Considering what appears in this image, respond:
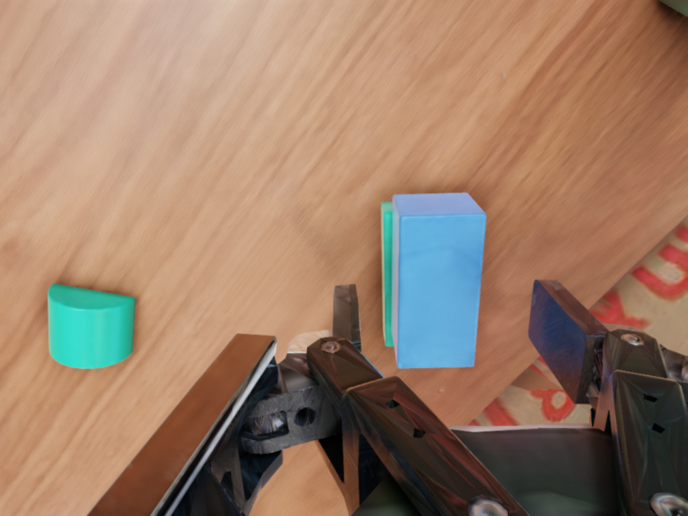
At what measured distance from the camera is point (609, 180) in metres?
0.207

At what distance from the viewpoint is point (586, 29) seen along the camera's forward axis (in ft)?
0.614

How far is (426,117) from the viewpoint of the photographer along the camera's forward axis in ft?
0.651

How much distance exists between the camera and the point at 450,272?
0.571 feet

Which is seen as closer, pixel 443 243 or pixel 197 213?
pixel 443 243

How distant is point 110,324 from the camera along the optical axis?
8.51 inches

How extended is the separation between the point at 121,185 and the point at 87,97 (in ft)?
0.118

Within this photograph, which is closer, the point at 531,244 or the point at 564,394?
the point at 531,244

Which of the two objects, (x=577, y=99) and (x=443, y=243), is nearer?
(x=443, y=243)

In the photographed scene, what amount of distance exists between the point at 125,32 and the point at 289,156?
7.5 cm

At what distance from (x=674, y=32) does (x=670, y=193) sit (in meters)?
0.063

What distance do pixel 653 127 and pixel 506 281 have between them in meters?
0.083

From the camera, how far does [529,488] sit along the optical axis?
3.22 inches

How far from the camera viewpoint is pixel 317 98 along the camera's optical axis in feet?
0.642

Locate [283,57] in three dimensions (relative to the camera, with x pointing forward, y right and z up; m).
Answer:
(0.190, -0.023, 0.076)

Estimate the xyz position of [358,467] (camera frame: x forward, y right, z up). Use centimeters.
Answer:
(9.7, 0.3, -4.1)

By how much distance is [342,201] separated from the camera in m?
0.211
